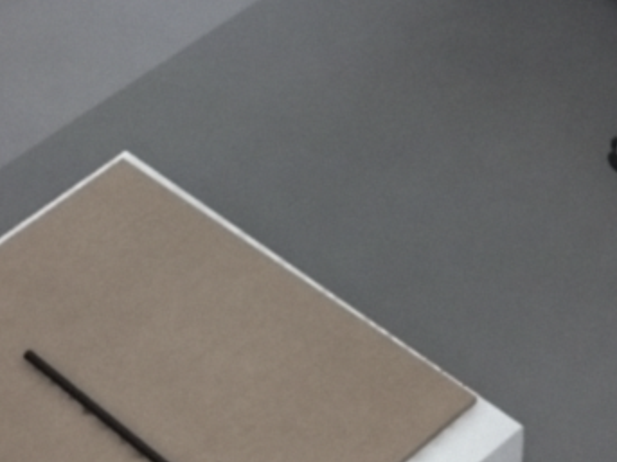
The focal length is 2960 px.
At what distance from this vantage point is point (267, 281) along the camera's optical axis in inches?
180.55

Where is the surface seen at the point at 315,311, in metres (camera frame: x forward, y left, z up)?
(4.537, -0.011, -0.124)

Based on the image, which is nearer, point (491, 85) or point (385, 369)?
point (385, 369)

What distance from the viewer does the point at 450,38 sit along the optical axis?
5130 mm

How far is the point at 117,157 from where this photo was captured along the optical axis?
15.804ft

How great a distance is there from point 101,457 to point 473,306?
69.2 centimetres

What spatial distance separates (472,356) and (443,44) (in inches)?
28.69

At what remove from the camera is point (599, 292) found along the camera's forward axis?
4.698 metres

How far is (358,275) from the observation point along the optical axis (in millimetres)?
4739

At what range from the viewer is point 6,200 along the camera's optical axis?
16.024 ft

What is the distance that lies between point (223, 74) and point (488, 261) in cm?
63.1

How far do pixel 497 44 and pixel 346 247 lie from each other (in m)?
0.549

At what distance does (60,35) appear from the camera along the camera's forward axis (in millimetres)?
5168

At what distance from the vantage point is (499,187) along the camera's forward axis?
191.70 inches

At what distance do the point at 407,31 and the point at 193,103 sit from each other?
40.5 cm

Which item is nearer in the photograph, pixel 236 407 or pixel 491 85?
pixel 236 407

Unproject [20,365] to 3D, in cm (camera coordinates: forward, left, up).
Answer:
(448.0, 43.5, -20.4)

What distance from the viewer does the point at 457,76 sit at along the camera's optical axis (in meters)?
5.062

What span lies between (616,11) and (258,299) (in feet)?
3.249

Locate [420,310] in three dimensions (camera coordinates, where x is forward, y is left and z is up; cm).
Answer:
(468.3, -17.6, -12.5)
